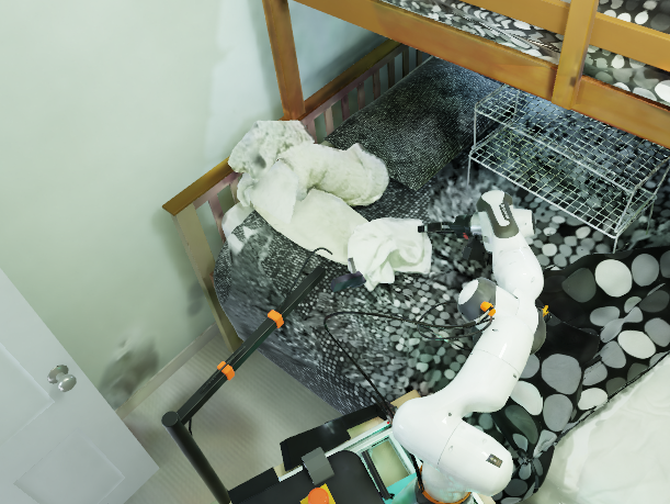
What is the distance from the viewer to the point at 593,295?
1862 millimetres

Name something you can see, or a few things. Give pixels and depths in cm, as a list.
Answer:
- emergency stop button (318, 501): 132.0 cm
- white crumpled cloth (368, 241): 199.6 cm
- cream crumpled cloth (283, 199): 219.4 cm

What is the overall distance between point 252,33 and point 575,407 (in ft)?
5.199

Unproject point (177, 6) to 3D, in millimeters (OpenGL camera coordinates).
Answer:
(-476, 741, -1938)

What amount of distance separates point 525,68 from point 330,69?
1.249 m

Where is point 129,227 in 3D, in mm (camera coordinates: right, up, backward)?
(-703, 83, -2217)

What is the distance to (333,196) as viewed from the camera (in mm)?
2211

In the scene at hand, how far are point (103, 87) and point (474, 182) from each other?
1258mm

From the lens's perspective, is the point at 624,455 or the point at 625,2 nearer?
the point at 625,2

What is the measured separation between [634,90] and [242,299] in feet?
4.511

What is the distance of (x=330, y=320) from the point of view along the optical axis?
1.993 meters

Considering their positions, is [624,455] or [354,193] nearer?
[624,455]

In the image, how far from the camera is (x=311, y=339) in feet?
6.652

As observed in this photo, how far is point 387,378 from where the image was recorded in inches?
73.94

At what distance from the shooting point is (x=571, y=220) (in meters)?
2.110

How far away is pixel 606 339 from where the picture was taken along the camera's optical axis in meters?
1.798

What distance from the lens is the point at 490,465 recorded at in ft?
3.943

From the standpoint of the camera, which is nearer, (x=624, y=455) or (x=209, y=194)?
(x=624, y=455)
